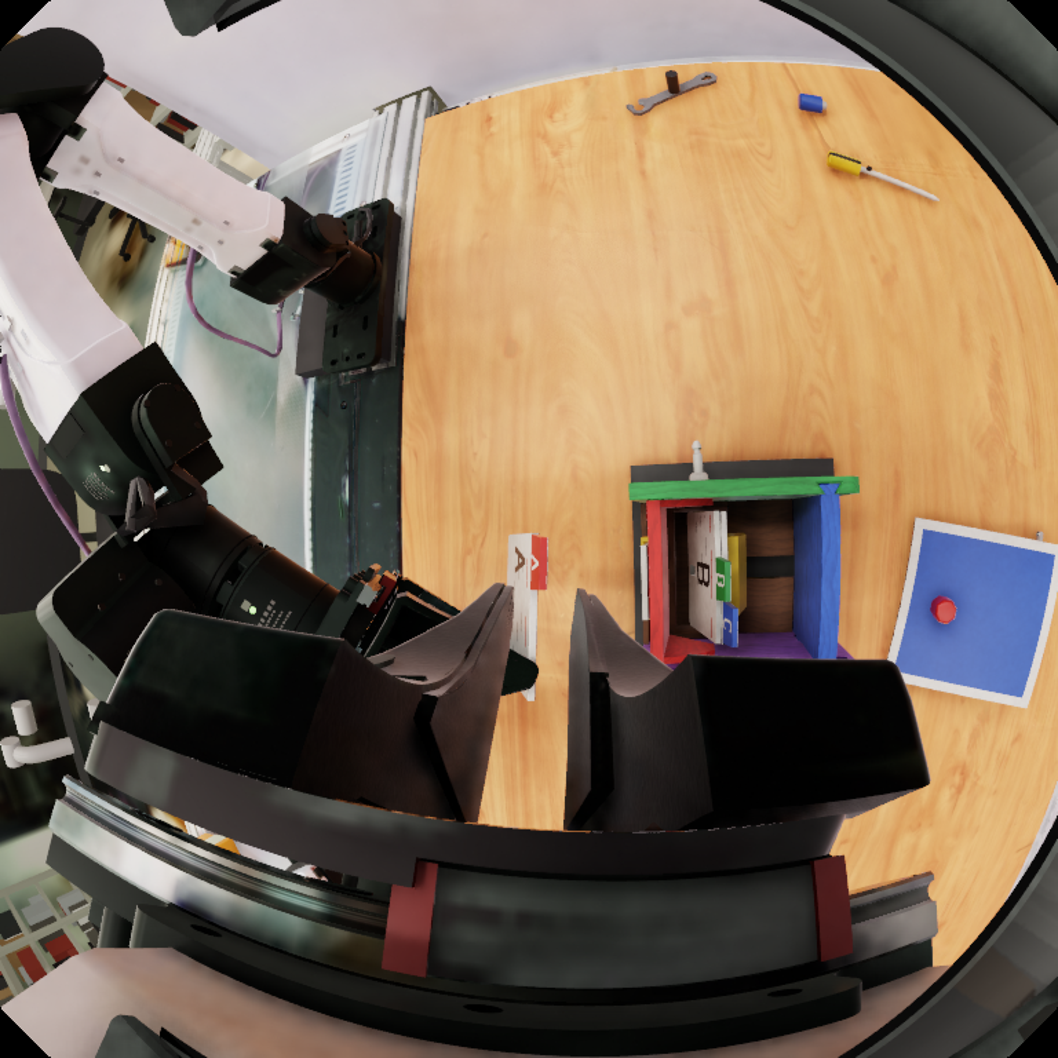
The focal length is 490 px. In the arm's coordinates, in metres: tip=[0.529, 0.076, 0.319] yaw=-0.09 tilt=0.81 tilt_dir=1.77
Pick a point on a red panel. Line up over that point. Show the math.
Red panel: pixel (668, 650)
Spot straight below the gripper: (639, 540)
Offset right in the image ~ 0.034 m
Offset up in the image ~ -0.064 m
Image right, in the arm's axes = (cos(yaw), sin(yaw)) = (cos(-0.09), sin(-0.09)) = (0.996, -0.090)
Image up, in the arm's axes = (-sin(yaw), cos(yaw)) = (0.090, 0.996)
Move = offset right * image right + offset up * image up = 0.034 * (0.996, -0.090) + (-0.064) * (0.090, 0.996) = (0.028, -0.067) m
New position = tip + move = (0.529, 0.076) + (0.028, -0.067) = (0.557, 0.009) m
Length of the move = sqrt(0.028**2 + (-0.067)**2) = 0.073 m
Lined up before moving (within 0.02 m)? 0.073 >= 0.02, so no
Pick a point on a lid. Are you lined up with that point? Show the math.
Lid: pixel (974, 588)
Spot straight below the gripper: (639, 540)
Offset right in the image ~ 0.286 m
Offset up in the image ~ -0.015 m
Image right, in the arm's axes = (cos(yaw), sin(yaw)) = (cos(-0.09), sin(-0.09)) = (0.996, -0.090)
Image up, in the arm's axes = (-sin(yaw), cos(yaw)) = (0.090, 0.996)
Move = offset right * image right + offset up * image up = 0.286 * (0.996, -0.090) + (-0.015) * (0.090, 0.996) = (0.284, -0.041) m
New position = tip + move = (0.529, 0.076) + (0.284, -0.041) = (0.813, 0.035) m
Length of the move = sqrt(0.284**2 + (-0.041)**2) = 0.287 m
Lined up (within 0.02 m)? 0.287 >= 0.02, so no
